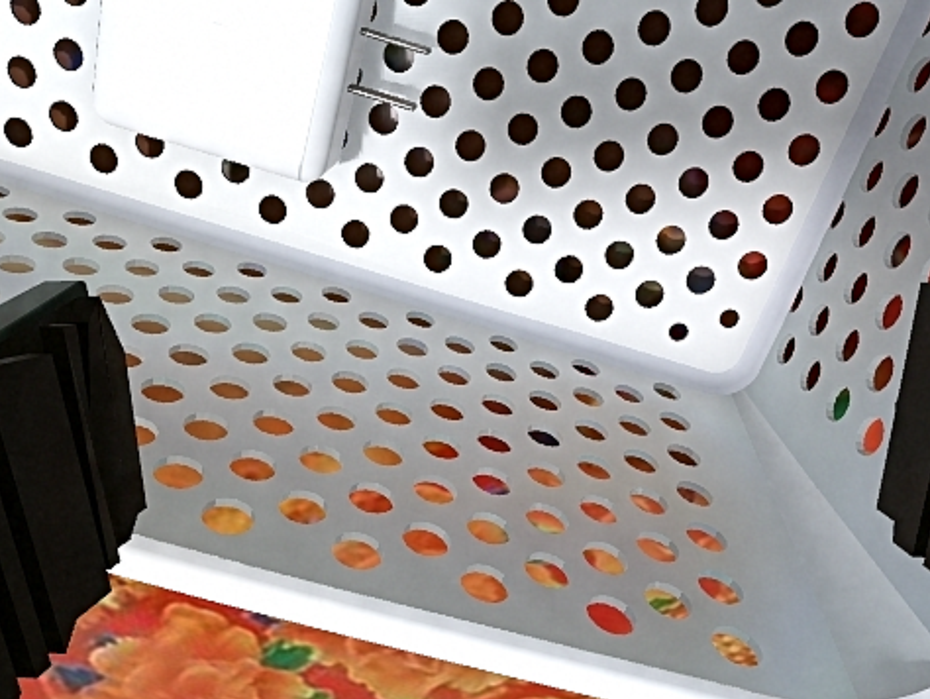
The lateral and vertical move bringing the gripper in line with the large white charger at (238, 59) is 6 centimetres to the left and 2 centimetres up.
Aiming the tool tip at the white perforated plastic basket at (803, 535) without moving forward requires 7 centimetres to the right and 7 centimetres down.
The point at (585, 448) lies roughly 11 centimetres from the fingertips.
Considering the point at (885, 399) and the point at (887, 10), the one nearest the gripper tips turns out to be the point at (885, 399).
The gripper's remaining advance to be level with the large white charger at (238, 59) is 12 centimetres.
